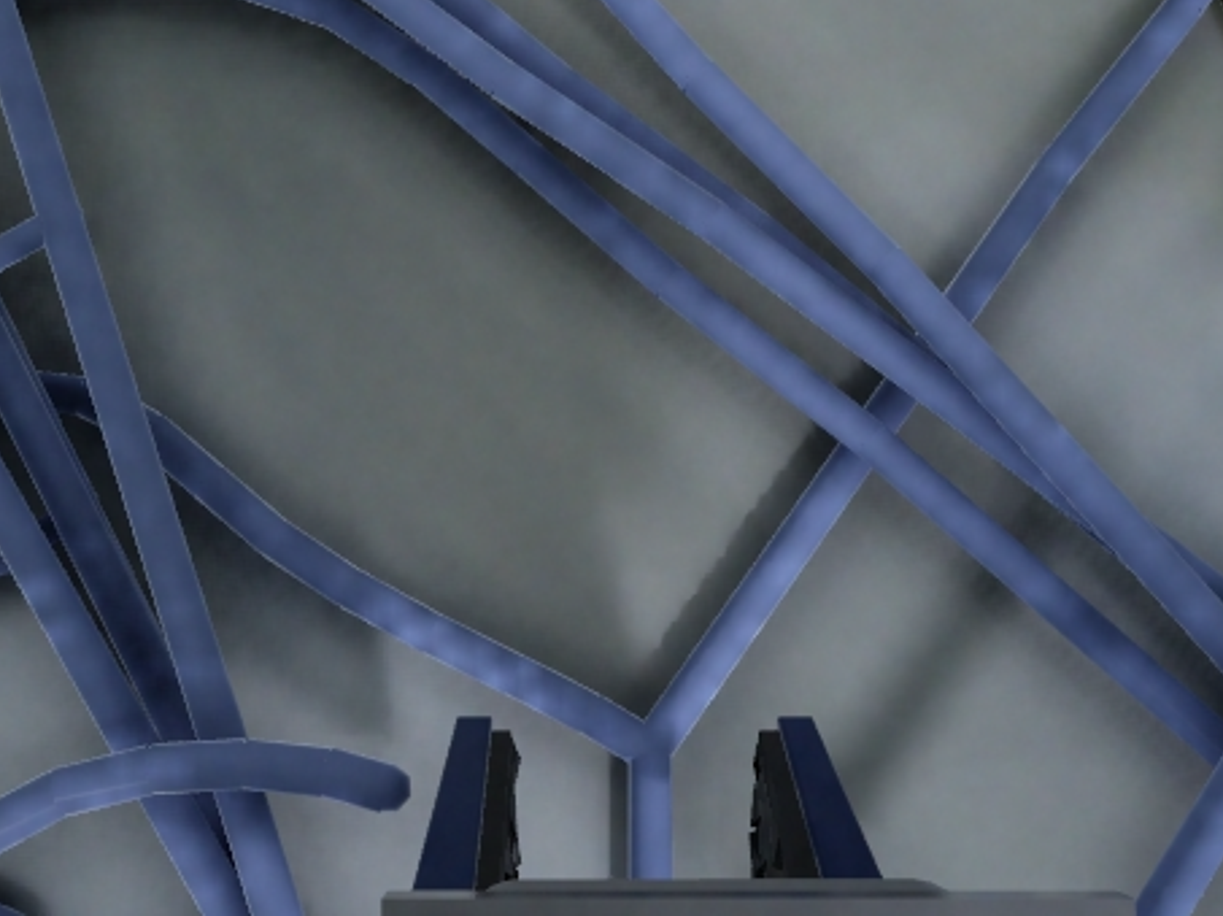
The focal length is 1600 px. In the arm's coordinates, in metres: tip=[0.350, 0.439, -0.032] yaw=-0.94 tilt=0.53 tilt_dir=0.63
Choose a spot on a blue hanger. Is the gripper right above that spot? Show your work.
Blue hanger: pixel (217, 495)
Where the gripper would land: (624, 837)
Offset right in the image ≈ -0.052 m
Offset up in the image ≈ 0.041 m
Image right, in the arm's axes = (cos(yaw), sin(yaw)) = (cos(-0.94), sin(-0.94)) = (0.590, -0.808)
Image up, in the arm's axes = (-sin(yaw), cos(yaw)) = (0.808, 0.590)
Move = offset right * image right + offset up * image up = -0.052 * (0.590, -0.808) + 0.041 * (0.808, 0.590) = (0.002, 0.066) m
New position = tip + move = (0.350, 0.439) + (0.002, 0.066) = (0.352, 0.505) m
Length of the move = sqrt(0.002^2 + 0.066^2) = 0.066 m
Lined up (within 0.02 m)? 0.066 >= 0.02, so no
